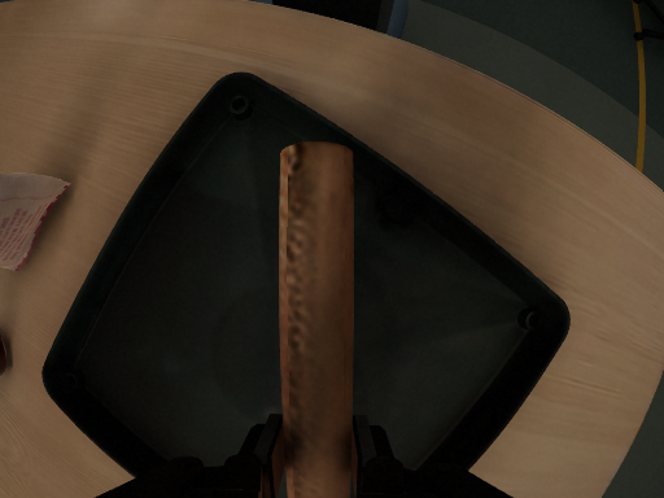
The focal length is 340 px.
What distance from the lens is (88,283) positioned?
192 millimetres

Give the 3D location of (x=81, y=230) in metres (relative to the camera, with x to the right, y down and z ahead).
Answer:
(-0.198, -0.015, 0.219)

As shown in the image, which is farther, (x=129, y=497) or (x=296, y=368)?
(x=296, y=368)

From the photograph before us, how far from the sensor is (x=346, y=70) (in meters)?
0.222

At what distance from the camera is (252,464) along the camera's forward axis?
0.091 metres

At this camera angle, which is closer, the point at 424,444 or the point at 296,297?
the point at 296,297

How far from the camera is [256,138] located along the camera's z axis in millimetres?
216

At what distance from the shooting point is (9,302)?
0.714 feet

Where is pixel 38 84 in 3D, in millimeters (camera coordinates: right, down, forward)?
(-293, -164, 223)

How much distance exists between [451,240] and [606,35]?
1.670m

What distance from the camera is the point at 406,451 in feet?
0.690

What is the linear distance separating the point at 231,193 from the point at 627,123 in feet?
5.026

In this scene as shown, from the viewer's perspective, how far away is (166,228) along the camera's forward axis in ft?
0.703

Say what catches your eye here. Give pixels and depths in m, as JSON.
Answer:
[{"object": "wooden rolling pin", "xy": [320, 266], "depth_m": 0.115}]

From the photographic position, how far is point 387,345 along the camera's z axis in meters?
0.212

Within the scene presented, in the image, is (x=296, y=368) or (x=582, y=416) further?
(x=582, y=416)

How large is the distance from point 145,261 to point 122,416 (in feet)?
0.422

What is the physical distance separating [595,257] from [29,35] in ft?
2.016
